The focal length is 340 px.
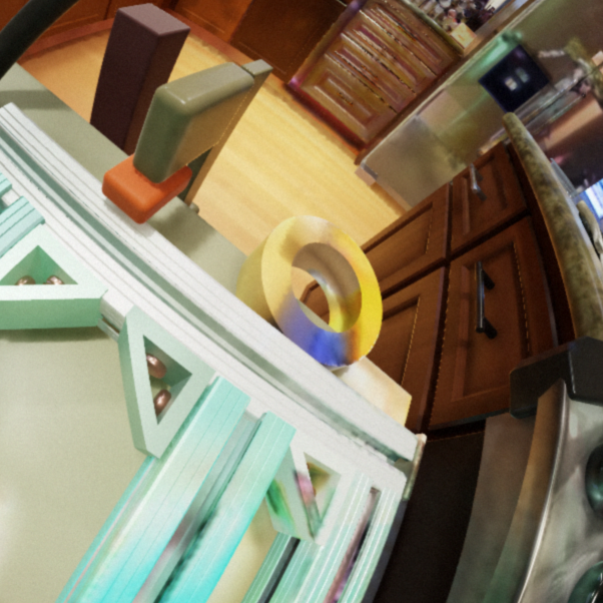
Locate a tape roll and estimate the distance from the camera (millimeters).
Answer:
(280, 246), 170 millimeters

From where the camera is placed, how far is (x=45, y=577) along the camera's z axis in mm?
76

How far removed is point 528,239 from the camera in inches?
14.48

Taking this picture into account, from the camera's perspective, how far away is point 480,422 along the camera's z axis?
0.288 m

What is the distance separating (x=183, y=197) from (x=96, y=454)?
142 mm

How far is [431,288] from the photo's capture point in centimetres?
50.1

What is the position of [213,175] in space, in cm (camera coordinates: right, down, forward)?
(-33.8, -49.0, 124.8)

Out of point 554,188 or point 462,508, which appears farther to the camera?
point 554,188

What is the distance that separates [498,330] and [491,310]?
0.036 m

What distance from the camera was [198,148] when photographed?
0.402 feet

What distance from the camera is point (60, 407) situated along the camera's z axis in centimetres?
11.0

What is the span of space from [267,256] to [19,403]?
0.427 ft

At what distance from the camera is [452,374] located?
354mm

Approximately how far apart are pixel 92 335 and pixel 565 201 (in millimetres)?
459

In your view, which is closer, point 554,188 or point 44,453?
point 44,453

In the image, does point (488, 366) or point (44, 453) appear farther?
point (488, 366)

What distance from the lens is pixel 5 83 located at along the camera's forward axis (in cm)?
13.1

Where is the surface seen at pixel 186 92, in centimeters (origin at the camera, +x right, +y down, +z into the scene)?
(-3.5, -6.5, 8.9)
